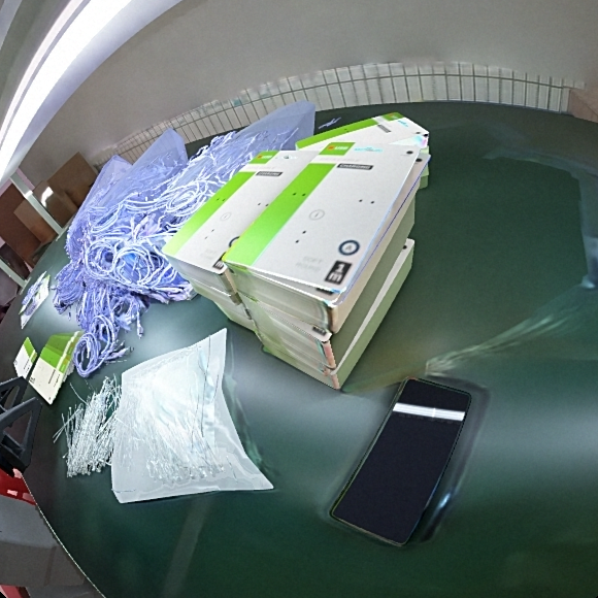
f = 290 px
Prompt: Does the camera see the card located at [53, 370] from a shorter distance than the black phone located at [399, 451]? Reply YES or NO.
Response: NO

Prompt: Depth to the surface at [113, 355], please.
Response: That's 43.1 centimetres.

Prompt: Estimate the distance that separates the surface at [343, 304] and the card located at [53, 370].
Response: That's roughly 63.6 centimetres.

Prompt: Camera-to-surface at [148, 227] range?
Response: Its depth is about 45.9 centimetres.

Prompt: The surface at [343, 304]: less than 40 centimetres from camera? Reply YES or NO.
Response: YES

